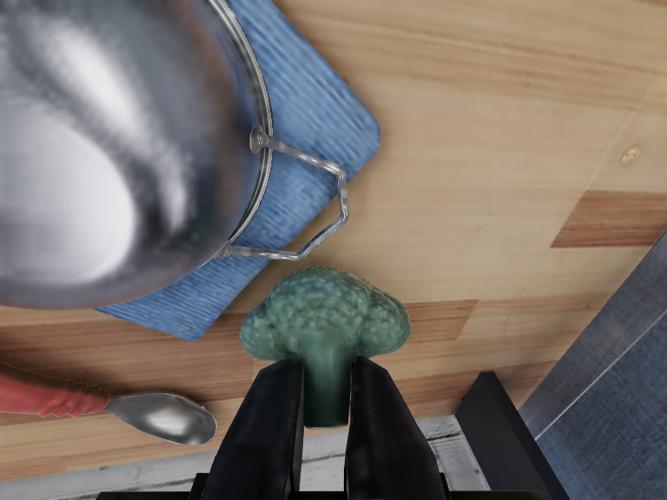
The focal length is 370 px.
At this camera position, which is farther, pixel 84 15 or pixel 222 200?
pixel 222 200

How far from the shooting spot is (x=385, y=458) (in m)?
0.085

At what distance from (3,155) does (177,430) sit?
6.26 inches

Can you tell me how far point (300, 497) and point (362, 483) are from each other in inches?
0.60

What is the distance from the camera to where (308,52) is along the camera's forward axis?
0.296 ft

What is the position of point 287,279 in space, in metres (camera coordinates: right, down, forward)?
(-0.014, 0.009, 0.117)

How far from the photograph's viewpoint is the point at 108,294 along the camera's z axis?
8.4 centimetres

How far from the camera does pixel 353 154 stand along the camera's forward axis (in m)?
0.108

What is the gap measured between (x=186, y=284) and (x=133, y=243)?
0.165 feet

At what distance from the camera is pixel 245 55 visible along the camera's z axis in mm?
86

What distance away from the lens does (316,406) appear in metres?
0.112

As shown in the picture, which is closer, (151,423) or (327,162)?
(327,162)

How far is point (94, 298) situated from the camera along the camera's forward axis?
84 millimetres

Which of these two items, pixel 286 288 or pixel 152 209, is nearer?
pixel 152 209

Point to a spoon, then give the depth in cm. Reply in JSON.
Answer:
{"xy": [165, 415], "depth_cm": 17.5}

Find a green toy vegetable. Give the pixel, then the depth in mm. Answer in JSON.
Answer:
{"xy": [314, 301], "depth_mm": 111}

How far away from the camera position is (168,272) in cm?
8.7

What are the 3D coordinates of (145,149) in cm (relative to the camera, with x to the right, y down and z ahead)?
(-3.3, -1.8, 6.6)

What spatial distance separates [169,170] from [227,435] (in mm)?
63
